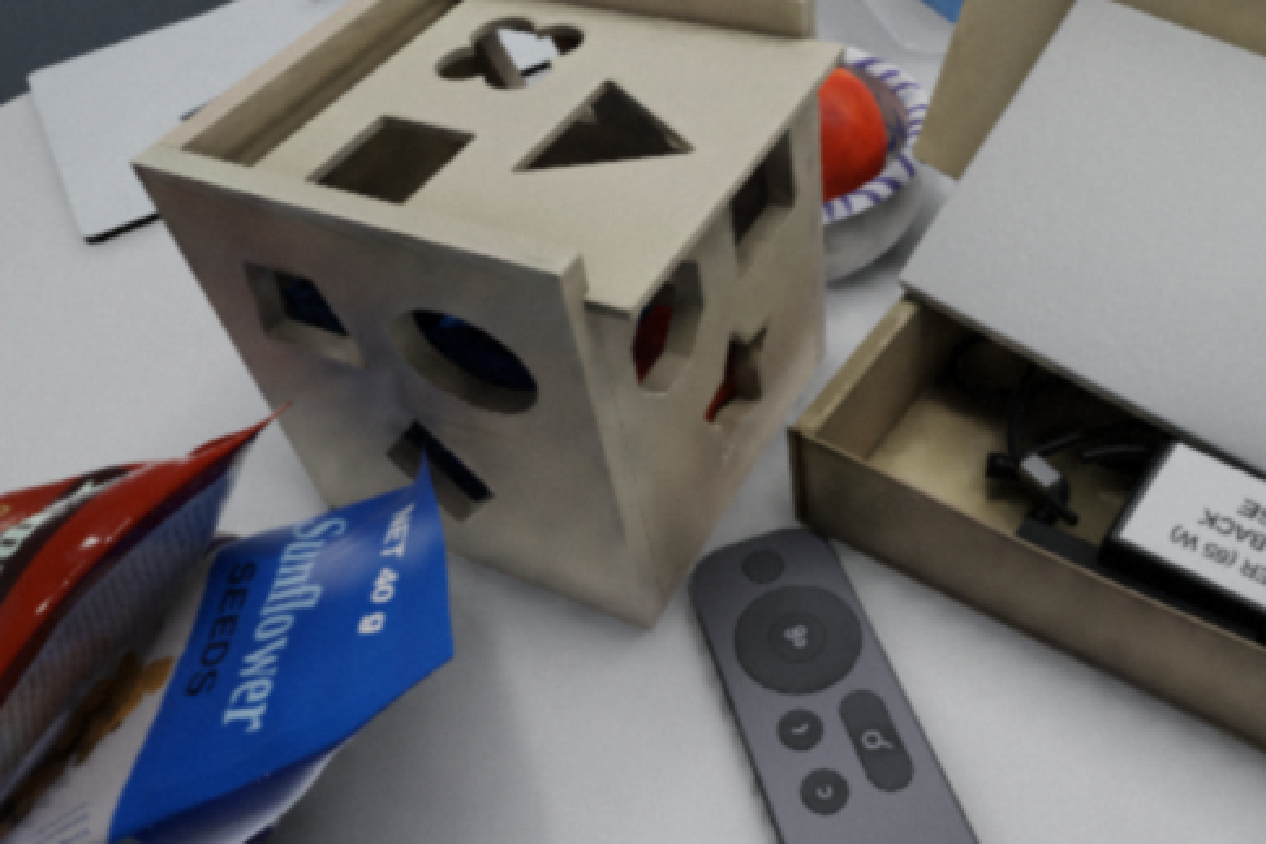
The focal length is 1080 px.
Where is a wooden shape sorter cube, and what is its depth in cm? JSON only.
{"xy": [365, 123], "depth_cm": 31.2}
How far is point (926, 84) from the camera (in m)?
0.540
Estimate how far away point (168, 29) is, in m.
0.658
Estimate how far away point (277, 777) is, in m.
0.211
